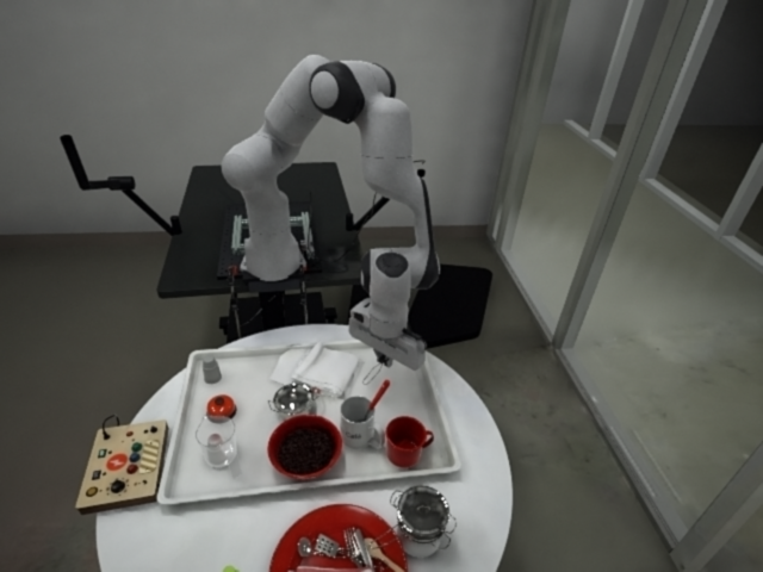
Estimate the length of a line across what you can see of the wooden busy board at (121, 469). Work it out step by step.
Actual size ≈ 19.5 cm
Edges: (115, 508), (129, 424)
Size in the image = sqrt((129 - 115)^2 + (508 - 424)^2) = 85 px
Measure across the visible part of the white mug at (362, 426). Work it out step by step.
Actual size ≈ 11.5 cm
Edges: (362, 397), (362, 447)
Size in the image = 447 - 397 = 50 px
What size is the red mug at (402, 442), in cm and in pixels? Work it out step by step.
Actual size ≈ 11.0 cm
Edges: (390, 460), (419, 420)
Size in the image = sqrt((419 - 390)^2 + (460 - 420)^2) = 49 px
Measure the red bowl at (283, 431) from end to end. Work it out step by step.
Actual size ≈ 16.5 cm
Edges: (267, 446), (342, 446)
Size in the image = 342 - 267 = 75 px
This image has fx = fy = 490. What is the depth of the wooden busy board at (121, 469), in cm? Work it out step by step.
Distance from the camera = focal length * actual size / size in the image = 490 * 19.5 / 85 = 112.4 cm
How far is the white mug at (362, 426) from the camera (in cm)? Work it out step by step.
Distance from the camera = focal length * actual size / size in the image = 490 * 11.5 / 50 = 112.7 cm
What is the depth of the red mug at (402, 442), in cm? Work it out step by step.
Distance from the camera = focal length * actual size / size in the image = 490 * 11.0 / 49 = 110.0 cm
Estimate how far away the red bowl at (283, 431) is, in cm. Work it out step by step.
Distance from the camera = focal length * actual size / size in the image = 490 * 16.5 / 75 = 107.8 cm
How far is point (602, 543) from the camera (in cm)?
172.7
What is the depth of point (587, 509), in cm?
182.9
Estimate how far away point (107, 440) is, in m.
1.097
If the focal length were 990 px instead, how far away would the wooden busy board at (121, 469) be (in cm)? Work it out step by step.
Distance from the camera = focal length * actual size / size in the image = 990 * 19.5 / 85 = 227.1 cm
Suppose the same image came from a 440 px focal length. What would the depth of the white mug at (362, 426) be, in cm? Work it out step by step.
Distance from the camera = focal length * actual size / size in the image = 440 * 11.5 / 50 = 101.2 cm
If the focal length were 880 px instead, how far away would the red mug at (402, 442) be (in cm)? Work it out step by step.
Distance from the camera = focal length * actual size / size in the image = 880 * 11.0 / 49 = 197.6 cm
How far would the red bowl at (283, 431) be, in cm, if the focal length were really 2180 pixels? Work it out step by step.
Distance from the camera = focal length * actual size / size in the image = 2180 * 16.5 / 75 = 479.6 cm
